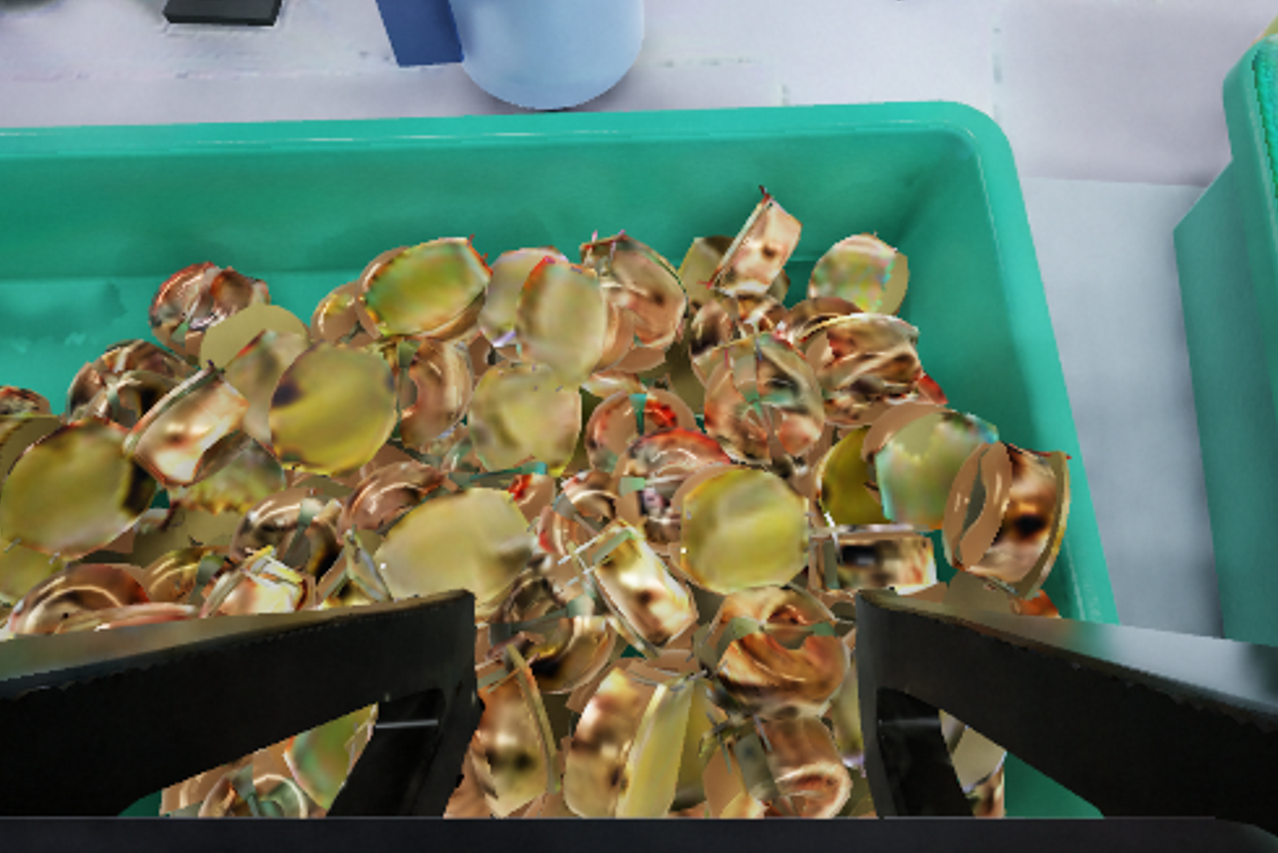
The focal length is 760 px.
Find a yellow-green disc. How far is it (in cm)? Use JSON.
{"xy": [71, 476], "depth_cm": 18.4}
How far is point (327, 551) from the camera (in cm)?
18.6
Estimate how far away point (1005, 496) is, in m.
0.155
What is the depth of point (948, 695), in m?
0.062
